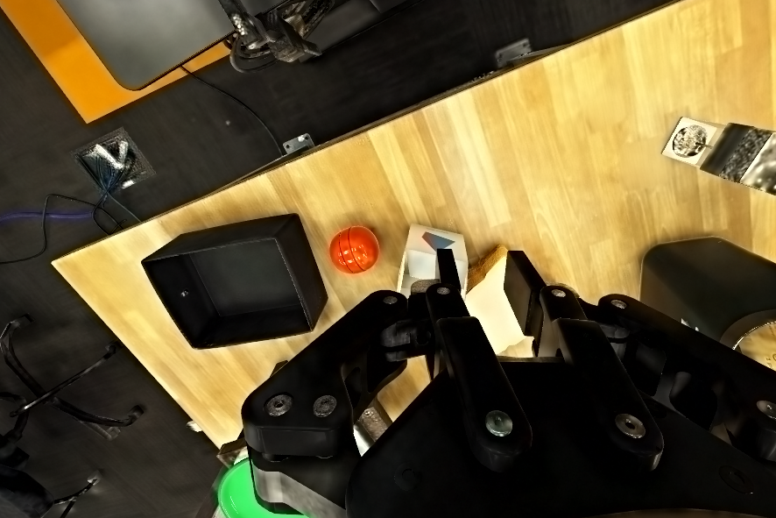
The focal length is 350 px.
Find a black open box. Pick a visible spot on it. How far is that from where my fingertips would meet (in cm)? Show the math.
Where the fingertips would meet: pixel (479, 268), depth ~ 17.0 cm
Black open box: pixel (217, 290), depth ~ 48.4 cm
Forward = object depth - fingertip depth = 48.4 - 17.0 = 31.4 cm
Right of the fingertips ~ -30.7 cm
Down from the fingertips ~ 7.1 cm
Distance = sqrt(forward**2 + right**2 + down**2) = sqrt(31.4**2 + (-30.7)**2 + 7.1**2) = 44.5 cm
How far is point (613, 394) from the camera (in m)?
0.08
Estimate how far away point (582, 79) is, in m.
0.38
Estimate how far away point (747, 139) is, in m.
0.30
